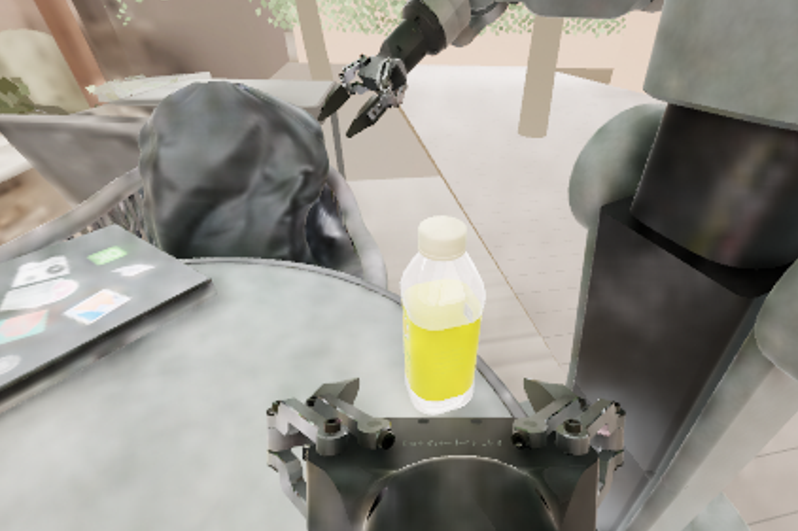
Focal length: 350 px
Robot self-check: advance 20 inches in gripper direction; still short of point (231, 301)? nope
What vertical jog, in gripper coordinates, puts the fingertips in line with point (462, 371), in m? 0.016 down
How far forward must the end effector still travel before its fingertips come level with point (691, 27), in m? 0.008
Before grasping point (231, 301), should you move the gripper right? nope
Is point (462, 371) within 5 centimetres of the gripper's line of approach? yep
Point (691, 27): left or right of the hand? right
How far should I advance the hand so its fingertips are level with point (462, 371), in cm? 5.7
